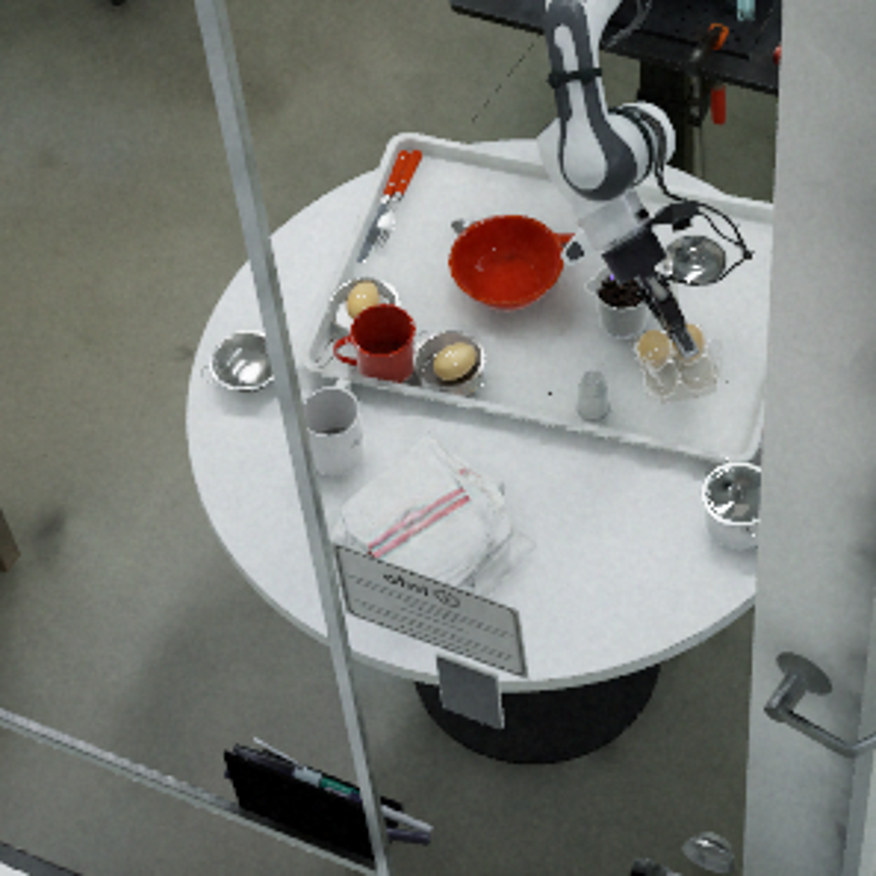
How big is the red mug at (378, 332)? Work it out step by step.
True size ≈ 10.3 cm
Edge pixels: (369, 377), (384, 304)
Size in the image = √((384 − 369)² + (377 − 304)²) = 75 px
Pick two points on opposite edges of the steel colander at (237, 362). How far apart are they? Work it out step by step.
True size ≈ 7.9 cm
Edge pixels: (237, 333), (237, 389)
Size in the image = 389 − 333 = 56 px
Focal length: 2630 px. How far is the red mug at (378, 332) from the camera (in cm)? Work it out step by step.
Depth = focal length × true size ÷ size in the image = 2630 × 10.3 ÷ 75 = 361.2 cm
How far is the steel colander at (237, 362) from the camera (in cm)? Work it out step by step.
Depth = focal length × true size ÷ size in the image = 2630 × 7.9 ÷ 56 = 371.0 cm
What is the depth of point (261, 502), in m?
3.548
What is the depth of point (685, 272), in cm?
372.3
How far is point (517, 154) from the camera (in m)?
3.851
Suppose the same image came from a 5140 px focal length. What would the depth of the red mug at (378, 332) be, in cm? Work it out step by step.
Depth = focal length × true size ÷ size in the image = 5140 × 10.3 ÷ 75 = 705.9 cm
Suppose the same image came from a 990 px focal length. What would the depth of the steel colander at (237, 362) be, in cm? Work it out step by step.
Depth = focal length × true size ÷ size in the image = 990 × 7.9 ÷ 56 = 139.7 cm
